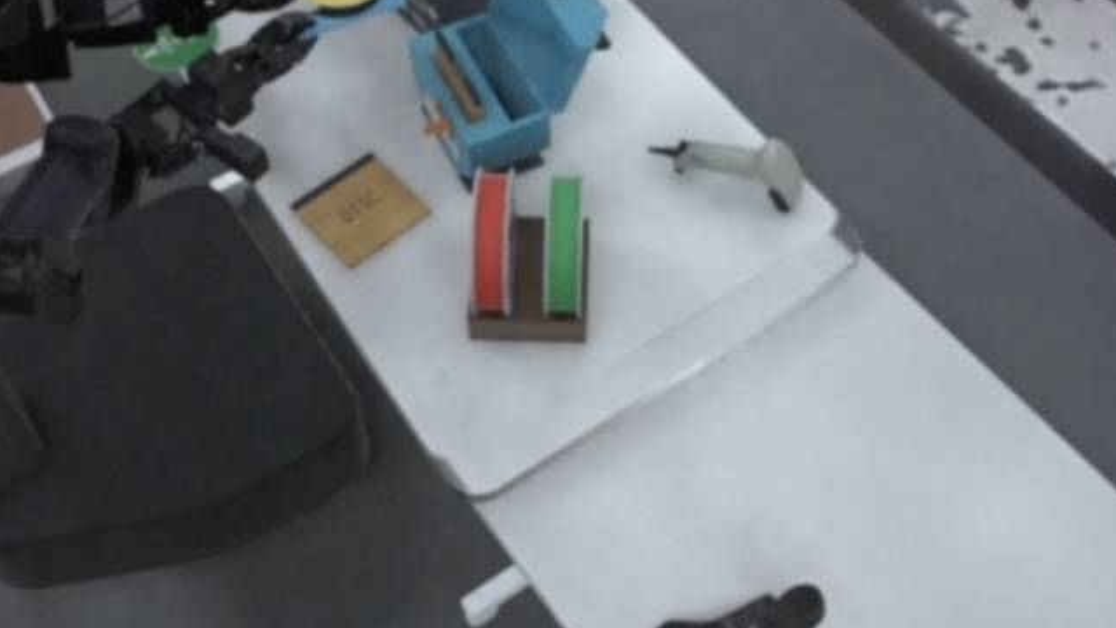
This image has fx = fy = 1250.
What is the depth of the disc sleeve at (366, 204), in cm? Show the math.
Real size ≈ 13.0 cm
Edge pixels: (319, 238), (400, 180)
Apparent size = √((400 − 319)² + (238 − 180)²) = 100 px
Distance from the camera = focal length × real size / apparent size = 1250 × 13.0 / 100 = 162.5 cm
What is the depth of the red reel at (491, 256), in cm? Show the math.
Real size ≈ 15.2 cm
Edge pixels: (490, 308), (495, 174)
Apparent size = √((495 − 490)² + (308 − 174)²) = 134 px
Distance from the camera = focal length × real size / apparent size = 1250 × 15.2 / 134 = 141.8 cm
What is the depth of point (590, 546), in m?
1.379
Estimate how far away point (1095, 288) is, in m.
2.436
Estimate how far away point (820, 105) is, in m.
2.711
